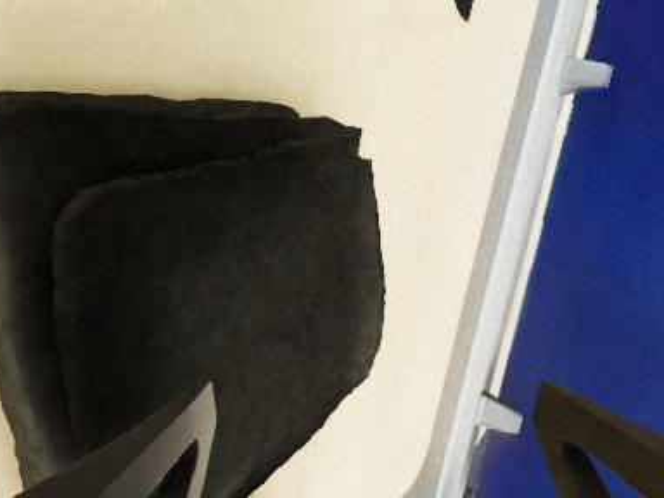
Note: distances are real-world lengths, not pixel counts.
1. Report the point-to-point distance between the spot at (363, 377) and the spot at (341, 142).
144 mm
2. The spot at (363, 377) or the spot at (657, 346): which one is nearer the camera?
The spot at (363, 377)
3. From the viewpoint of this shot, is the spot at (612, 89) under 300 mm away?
No
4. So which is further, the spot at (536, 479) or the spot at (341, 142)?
The spot at (536, 479)
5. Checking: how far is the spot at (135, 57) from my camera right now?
149 mm
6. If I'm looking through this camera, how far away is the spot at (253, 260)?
148 mm
